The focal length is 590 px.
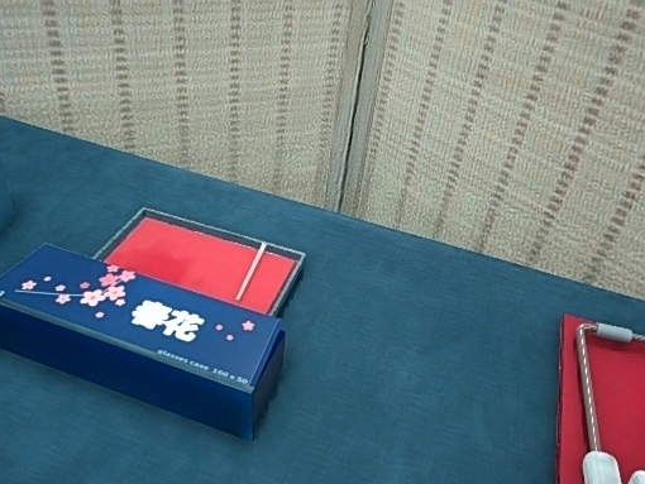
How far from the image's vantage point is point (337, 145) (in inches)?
33.09

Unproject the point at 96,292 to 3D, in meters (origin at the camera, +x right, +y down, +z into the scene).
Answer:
(-0.126, 0.028, 0.325)

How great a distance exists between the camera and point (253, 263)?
0.392 meters

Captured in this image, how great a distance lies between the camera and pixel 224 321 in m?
0.317

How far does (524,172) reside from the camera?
66.2 centimetres

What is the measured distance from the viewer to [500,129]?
666mm

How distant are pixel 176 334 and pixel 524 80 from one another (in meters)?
0.483

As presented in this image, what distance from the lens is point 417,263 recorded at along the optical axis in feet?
1.417

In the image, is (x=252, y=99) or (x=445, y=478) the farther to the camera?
(x=252, y=99)

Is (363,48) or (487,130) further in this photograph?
(363,48)

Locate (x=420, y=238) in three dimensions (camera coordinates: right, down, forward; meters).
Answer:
(0.076, -0.003, 0.457)

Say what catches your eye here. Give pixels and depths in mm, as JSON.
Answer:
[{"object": "dark blue box", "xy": [137, 326], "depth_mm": 308}]

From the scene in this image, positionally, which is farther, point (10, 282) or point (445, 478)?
point (10, 282)

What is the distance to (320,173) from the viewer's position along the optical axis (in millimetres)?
869

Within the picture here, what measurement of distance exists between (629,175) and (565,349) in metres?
0.290

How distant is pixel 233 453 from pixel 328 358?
83mm

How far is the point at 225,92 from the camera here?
2.390ft

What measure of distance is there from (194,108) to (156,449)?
51.2 cm
